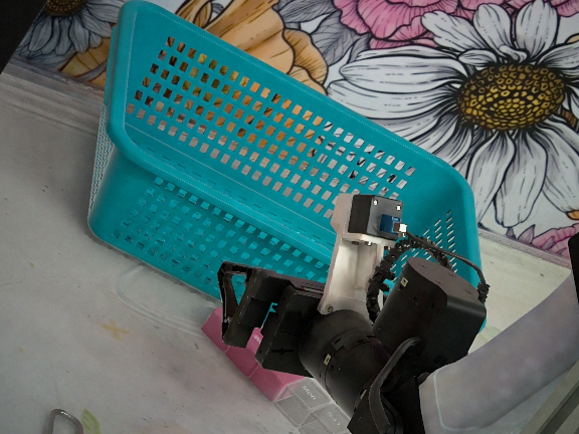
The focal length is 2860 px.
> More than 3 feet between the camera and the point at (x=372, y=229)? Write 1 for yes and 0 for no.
1
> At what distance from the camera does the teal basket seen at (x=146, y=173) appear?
around 7.3 feet
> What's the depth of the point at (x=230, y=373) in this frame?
around 7.4 feet
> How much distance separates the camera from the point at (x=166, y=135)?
around 8.1 feet
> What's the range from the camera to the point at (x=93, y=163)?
around 7.8 feet
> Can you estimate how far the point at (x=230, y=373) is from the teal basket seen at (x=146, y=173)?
around 0.6 feet
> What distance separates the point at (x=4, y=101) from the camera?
around 7.8 feet
